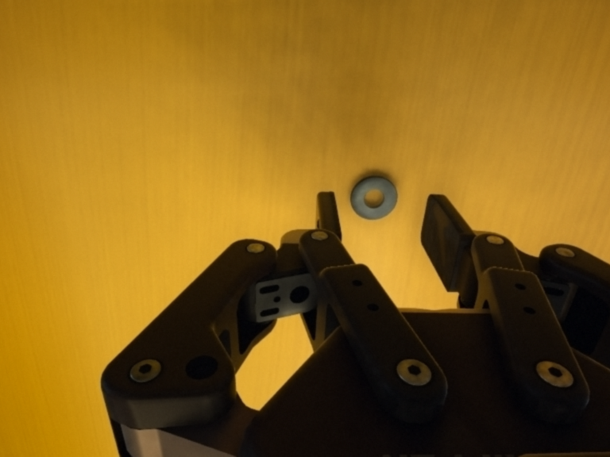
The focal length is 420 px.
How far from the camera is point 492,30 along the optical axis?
0.153 metres

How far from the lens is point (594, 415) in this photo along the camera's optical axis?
2.87 inches

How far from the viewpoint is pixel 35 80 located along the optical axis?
0.160 meters

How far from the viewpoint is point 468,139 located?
0.172 metres

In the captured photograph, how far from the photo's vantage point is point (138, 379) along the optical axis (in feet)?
0.247

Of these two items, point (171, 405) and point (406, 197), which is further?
point (406, 197)

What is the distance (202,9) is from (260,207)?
0.079 meters

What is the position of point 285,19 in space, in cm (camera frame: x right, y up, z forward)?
(-0.7, 7.5, 15.1)

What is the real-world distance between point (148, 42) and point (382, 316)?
132 millimetres

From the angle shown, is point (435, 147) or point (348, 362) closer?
point (348, 362)

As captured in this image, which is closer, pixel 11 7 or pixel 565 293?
pixel 565 293

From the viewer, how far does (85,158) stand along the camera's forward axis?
174mm

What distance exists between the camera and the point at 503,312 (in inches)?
3.52

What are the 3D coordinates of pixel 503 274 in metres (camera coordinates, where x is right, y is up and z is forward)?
(0.048, -0.011, 0.101)

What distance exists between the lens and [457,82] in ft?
0.530

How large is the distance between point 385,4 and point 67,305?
0.196m

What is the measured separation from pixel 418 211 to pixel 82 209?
0.147m
